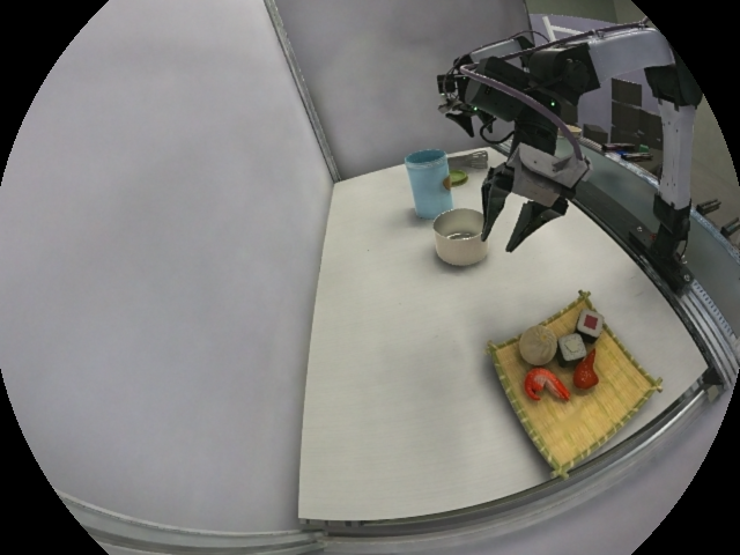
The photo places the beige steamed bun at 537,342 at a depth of 0.297 metres.
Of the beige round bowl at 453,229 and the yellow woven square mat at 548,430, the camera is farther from the beige round bowl.
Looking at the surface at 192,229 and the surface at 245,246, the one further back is the surface at 245,246.
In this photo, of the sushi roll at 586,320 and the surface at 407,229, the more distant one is the surface at 407,229.
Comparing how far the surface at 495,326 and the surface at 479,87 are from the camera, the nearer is the surface at 479,87.
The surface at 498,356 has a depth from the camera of 0.324 metres.
